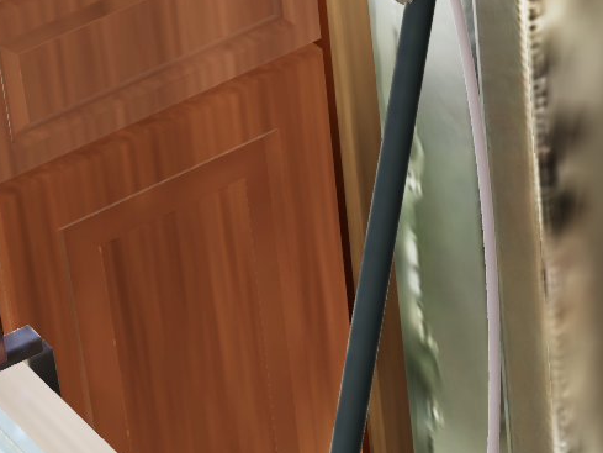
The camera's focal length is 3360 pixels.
(1) What's the camera depth reading for the drawer at pixel x=24, y=63 in m? Number only.
Solution: 2.35
(2) What's the depth to the point at x=178, y=325 in m? Number only.
Solution: 2.56
(3) From this vantage point, how far off is the point at x=105, y=191 in m? Number only.
Solution: 2.45
(4) Work out which of the point at x=296, y=205 and the point at x=380, y=175 is closer to the camera.
Solution: point at x=380, y=175
(5) Estimate depth: the point at x=211, y=29. [m] Number only.
Solution: 2.44
